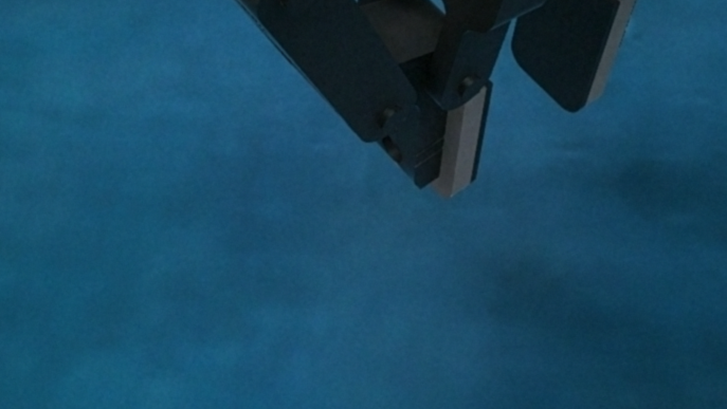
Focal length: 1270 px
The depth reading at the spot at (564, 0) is 0.25 m.
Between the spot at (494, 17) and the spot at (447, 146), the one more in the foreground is the spot at (494, 17).
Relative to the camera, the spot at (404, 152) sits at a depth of 0.24 m.
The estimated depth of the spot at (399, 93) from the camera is 0.20 m.
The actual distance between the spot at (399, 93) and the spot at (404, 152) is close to 0.04 m.
